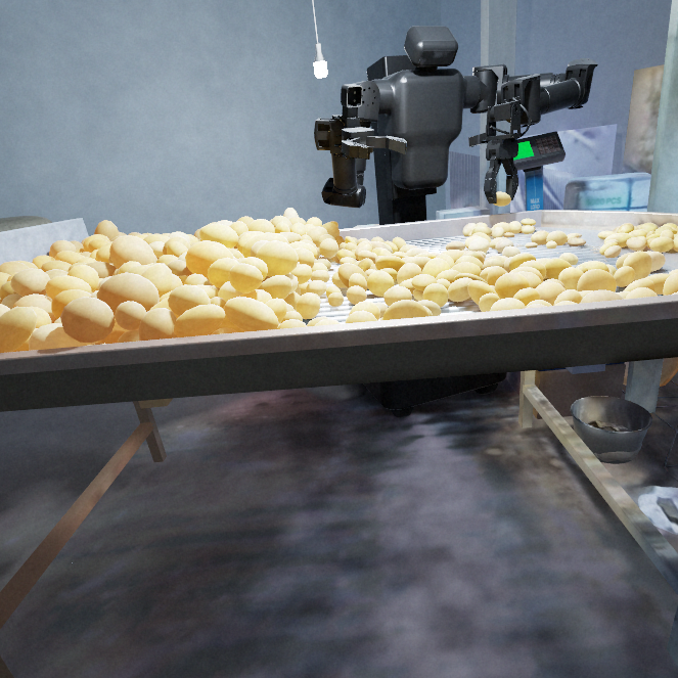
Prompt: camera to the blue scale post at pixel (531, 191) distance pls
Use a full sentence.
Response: The image puts the blue scale post at pixel (531, 191) at a depth of 1.83 m.

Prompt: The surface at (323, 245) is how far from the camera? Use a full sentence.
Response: The estimated depth of the surface at (323, 245) from the camera is 1.10 m.

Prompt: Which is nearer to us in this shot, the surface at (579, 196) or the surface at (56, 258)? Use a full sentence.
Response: Looking at the surface at (579, 196) and the surface at (56, 258), what sits nearer the lens is the surface at (56, 258).

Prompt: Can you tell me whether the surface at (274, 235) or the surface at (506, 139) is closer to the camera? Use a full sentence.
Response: Comparing the surface at (274, 235) with the surface at (506, 139), the nearer to the camera is the surface at (274, 235).

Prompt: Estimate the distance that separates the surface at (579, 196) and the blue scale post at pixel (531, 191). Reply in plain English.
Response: Straight-line distance, the surface at (579, 196) to the blue scale post at pixel (531, 191): 0.54 m.

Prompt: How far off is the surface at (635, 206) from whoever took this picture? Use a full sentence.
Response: In camera coordinates, the surface at (635, 206) has a depth of 2.09 m.

